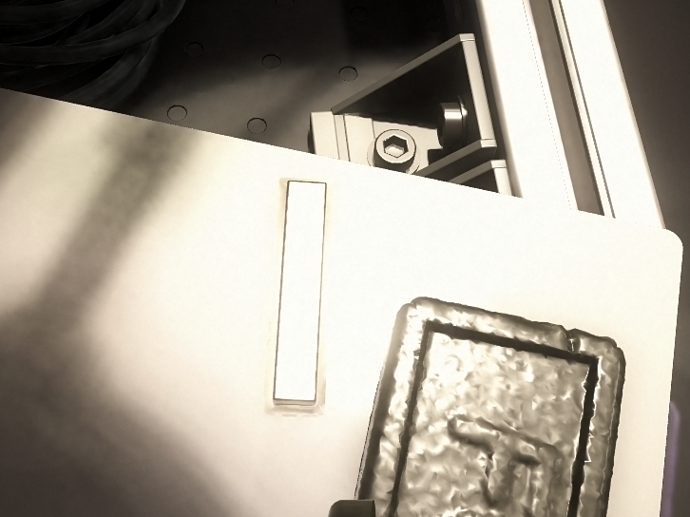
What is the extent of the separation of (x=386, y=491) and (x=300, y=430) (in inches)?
1.54

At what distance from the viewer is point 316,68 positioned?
34.3cm

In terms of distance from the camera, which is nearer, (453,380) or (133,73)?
(453,380)

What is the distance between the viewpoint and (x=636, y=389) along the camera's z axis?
0.813ft

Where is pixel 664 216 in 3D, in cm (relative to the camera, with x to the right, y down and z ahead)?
(10.3, -1.4, 33.6)

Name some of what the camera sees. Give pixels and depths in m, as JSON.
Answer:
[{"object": "grey cable coil", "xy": [23, 66], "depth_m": 0.311}]

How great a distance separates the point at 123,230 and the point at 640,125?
184 millimetres

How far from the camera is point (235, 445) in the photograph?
9.38 inches

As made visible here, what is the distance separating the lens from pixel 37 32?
1.068ft

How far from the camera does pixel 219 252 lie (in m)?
0.258

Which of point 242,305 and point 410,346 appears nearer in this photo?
point 410,346

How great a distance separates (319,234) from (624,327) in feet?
0.256

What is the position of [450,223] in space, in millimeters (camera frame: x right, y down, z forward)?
(27, -9, 264)

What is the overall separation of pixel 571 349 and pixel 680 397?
0.103 meters

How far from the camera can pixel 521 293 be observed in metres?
0.257

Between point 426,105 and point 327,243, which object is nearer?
point 327,243

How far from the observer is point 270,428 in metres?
0.240

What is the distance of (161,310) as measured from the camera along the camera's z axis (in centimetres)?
25.1
